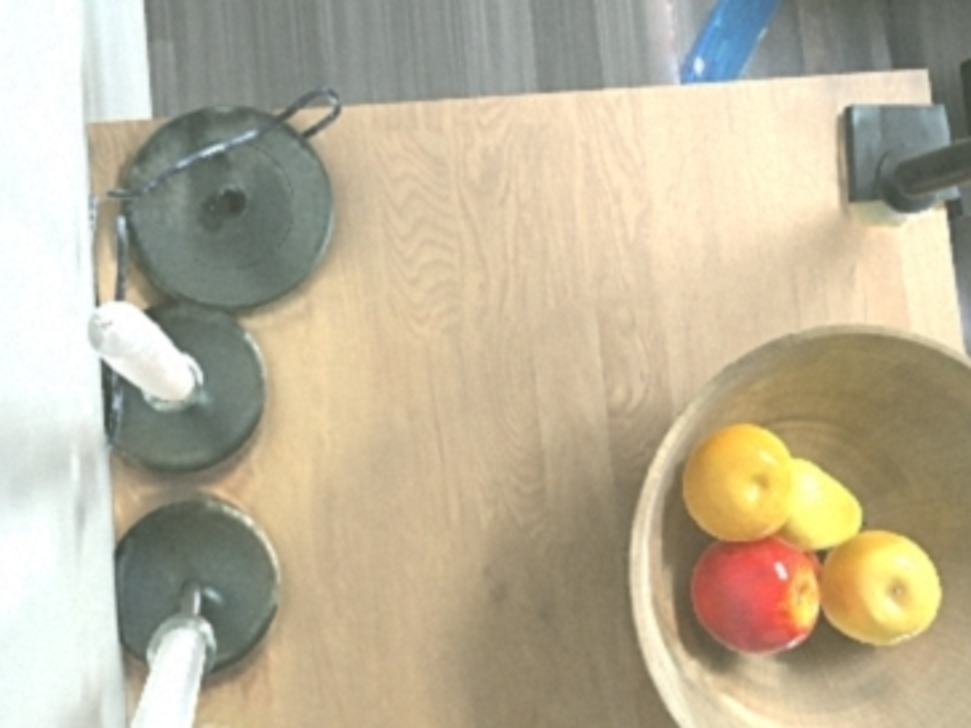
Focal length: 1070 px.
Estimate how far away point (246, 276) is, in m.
0.736
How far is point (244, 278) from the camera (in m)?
0.736
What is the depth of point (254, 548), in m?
0.735
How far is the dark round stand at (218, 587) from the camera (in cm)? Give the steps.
Physical span ≈ 10.9 cm
Opposite edges: (115, 594), (279, 583)
Span in pixels = √((279 − 115)² + (594 − 583)²) = 164 px
Distance from the camera = focal length × physical span ÷ span in pixels = 1070 × 10.9 ÷ 164 = 71.1 cm
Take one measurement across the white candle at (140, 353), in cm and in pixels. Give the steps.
Physical span ≈ 1.9 cm
Opposite edges: (120, 374), (162, 332)
Span in pixels = √((162 − 120)² + (374 − 332)²) = 59 px
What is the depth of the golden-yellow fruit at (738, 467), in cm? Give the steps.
Physical span ≈ 7.6 cm
Opposite edges: (738, 424), (738, 541)
Span in pixels = 541 − 424 = 117 px
Distance from the camera = focal length × physical span ÷ span in pixels = 1070 × 7.6 ÷ 117 = 69.5 cm
